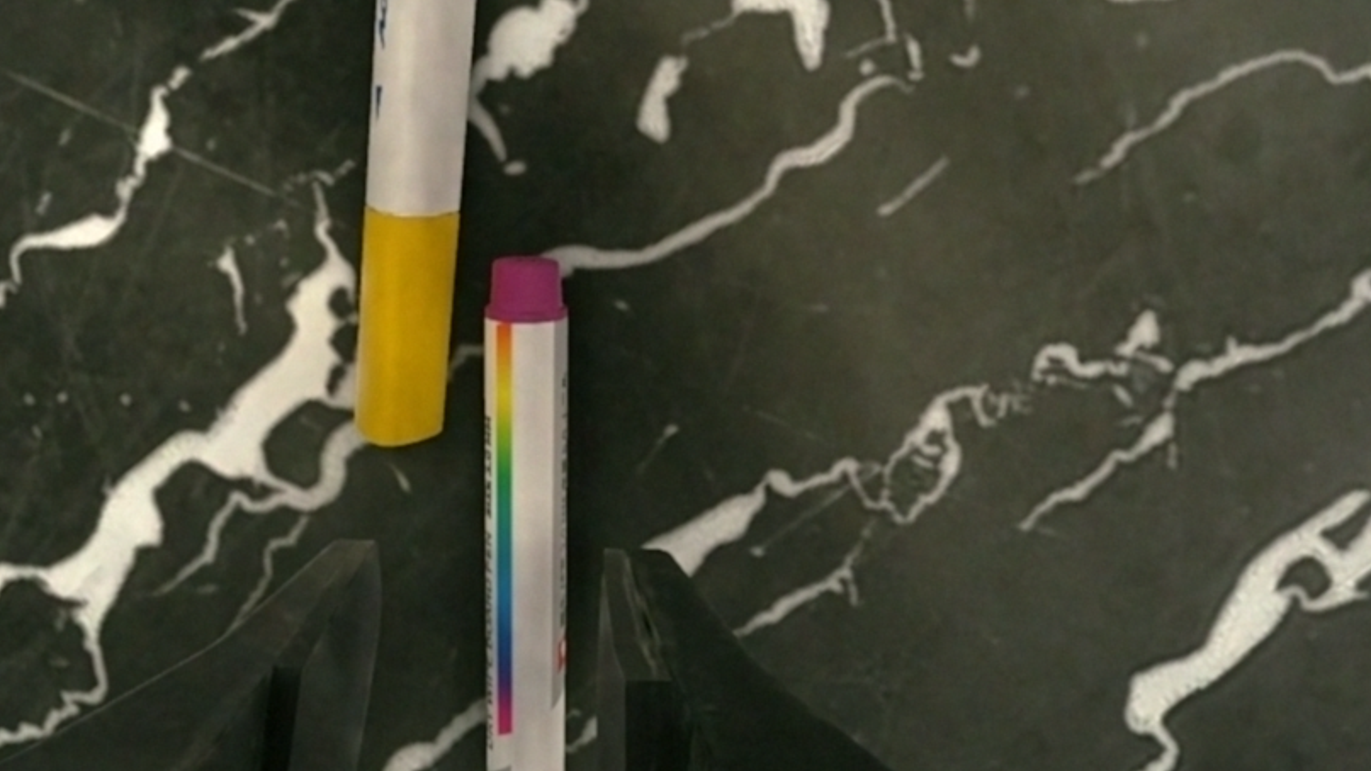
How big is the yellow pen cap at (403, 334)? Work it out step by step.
Physical size ≈ 3.0 cm
Edges: (395, 444), (412, 215)
Size in pixels = √((412 − 395)² + (444 − 215)²) = 230 px
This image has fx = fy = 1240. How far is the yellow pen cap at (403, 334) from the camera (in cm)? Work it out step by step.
Depth = focal length × physical size / size in pixels = 1240 × 3.0 / 230 = 16.2 cm
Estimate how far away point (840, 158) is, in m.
0.168
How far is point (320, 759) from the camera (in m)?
0.111
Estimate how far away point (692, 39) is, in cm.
16.7
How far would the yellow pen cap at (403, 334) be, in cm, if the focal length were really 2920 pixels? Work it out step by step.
Depth = focal length × physical size / size in pixels = 2920 × 3.0 / 230 = 38.1 cm
